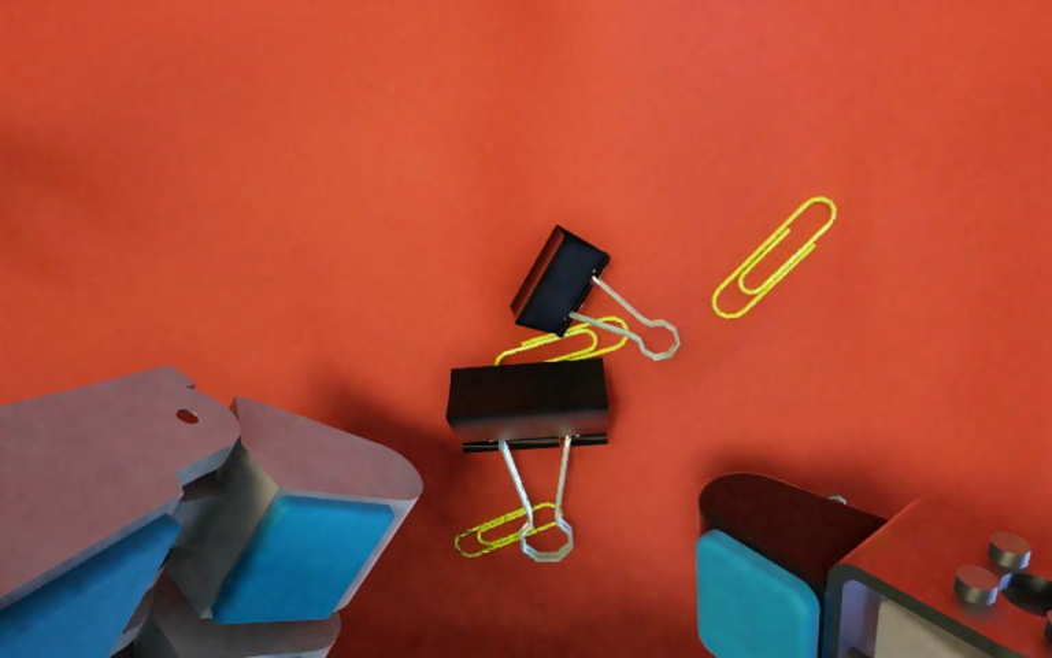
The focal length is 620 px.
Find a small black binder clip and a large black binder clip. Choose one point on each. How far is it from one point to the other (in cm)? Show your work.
Small black binder clip: pixel (567, 289), depth ~ 11.2 cm
Large black binder clip: pixel (488, 398), depth ~ 11.7 cm
Gap across the image ~ 2.5 cm
Depth gap = 11.7 - 11.2 = 0.5 cm
Distance = sqrt(gap across the image**2 + depth gap**2) = sqrt(2.5**2 + 0.5**2) = 2.5 cm
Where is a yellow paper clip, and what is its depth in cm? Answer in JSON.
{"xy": [786, 267], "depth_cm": 11.3}
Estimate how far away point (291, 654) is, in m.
0.099
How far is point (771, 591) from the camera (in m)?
0.081
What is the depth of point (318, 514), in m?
0.085
